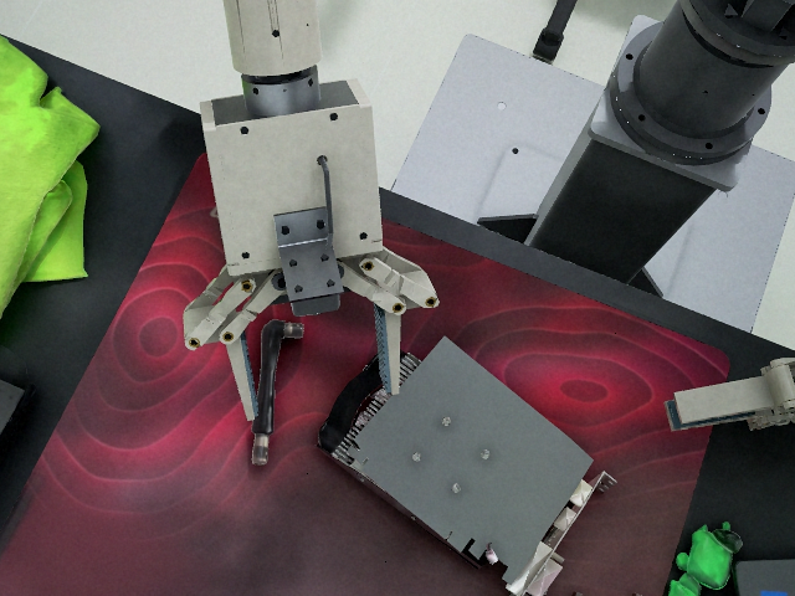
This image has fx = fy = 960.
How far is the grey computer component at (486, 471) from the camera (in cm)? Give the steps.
True size ≈ 11.1 cm
Endpoints: (436, 531), (537, 411)
Size in pixels = sqrt((537 - 436)^2 + (531 - 411)^2) = 157 px
Depth = focal length * true size / size in pixels = 960 * 11.1 / 157 = 67.9 cm
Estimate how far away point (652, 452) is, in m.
0.704
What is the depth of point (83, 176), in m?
0.765
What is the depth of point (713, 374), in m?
0.725
